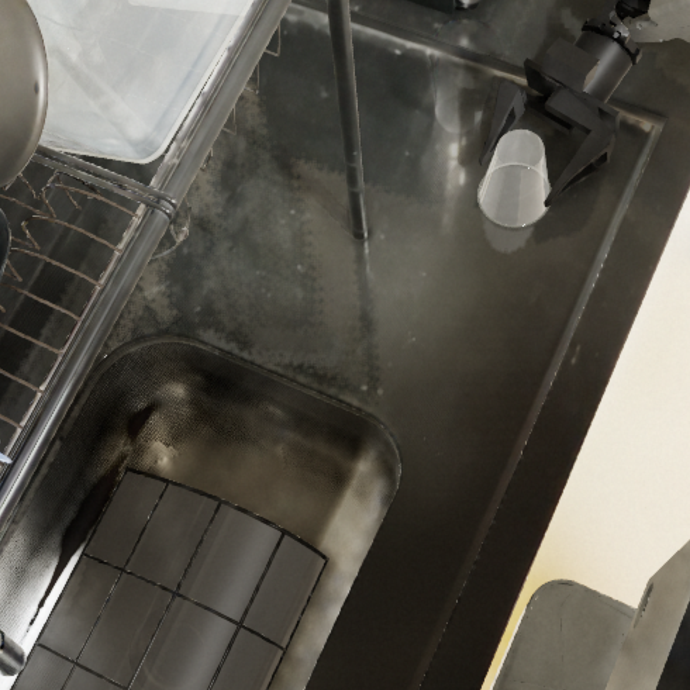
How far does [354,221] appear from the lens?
1.170m

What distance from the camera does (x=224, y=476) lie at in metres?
1.253

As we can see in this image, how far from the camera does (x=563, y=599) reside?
5.509 feet

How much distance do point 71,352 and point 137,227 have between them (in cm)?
8.4

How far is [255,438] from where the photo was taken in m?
1.264

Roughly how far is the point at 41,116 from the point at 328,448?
0.637 metres

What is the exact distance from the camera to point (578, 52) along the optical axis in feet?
3.540

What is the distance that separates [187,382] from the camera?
1.272 metres

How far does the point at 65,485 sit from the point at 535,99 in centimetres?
60.5

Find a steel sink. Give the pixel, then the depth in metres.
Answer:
(256, 437), 1.264 metres

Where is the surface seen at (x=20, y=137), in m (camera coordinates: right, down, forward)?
(-0.183, -0.117, 0.677)

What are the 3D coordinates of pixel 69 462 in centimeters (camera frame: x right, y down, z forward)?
(-27.7, 11.8, 120.2)

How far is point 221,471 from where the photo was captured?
1255 millimetres

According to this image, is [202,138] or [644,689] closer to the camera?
[644,689]

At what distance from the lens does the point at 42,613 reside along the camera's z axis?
3.958 feet

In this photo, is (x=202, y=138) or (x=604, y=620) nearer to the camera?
(x=202, y=138)

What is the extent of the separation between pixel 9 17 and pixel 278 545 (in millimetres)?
638

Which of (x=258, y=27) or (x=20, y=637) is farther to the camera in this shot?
(x=20, y=637)
